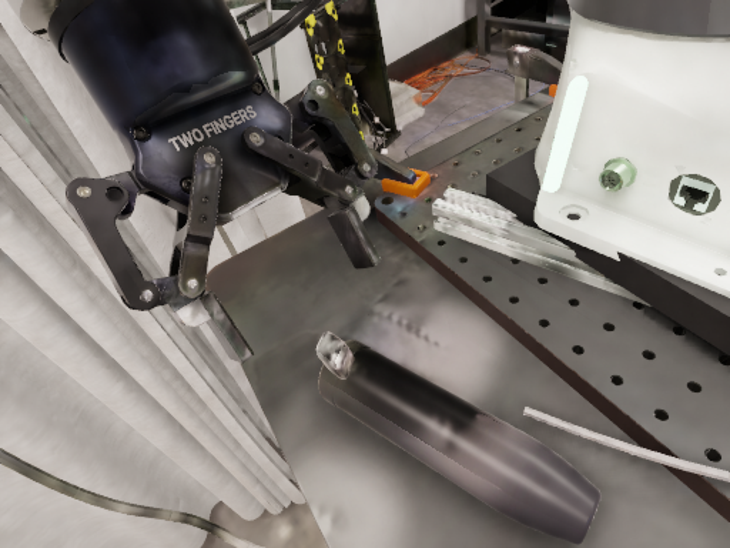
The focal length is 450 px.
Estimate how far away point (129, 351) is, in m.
0.570
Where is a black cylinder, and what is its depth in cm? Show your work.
Location: (489, 448)
Edge pixels: (317, 356), (592, 520)
Apparent size = sqrt((592 - 317)^2 + (520 - 356)^2) = 320 px
Real size ≈ 14.5 cm
Distance from the camera = focal length * real size / apparent size = 450 * 14.5 / 320 = 20.4 cm
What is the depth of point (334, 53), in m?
1.573
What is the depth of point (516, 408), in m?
0.262
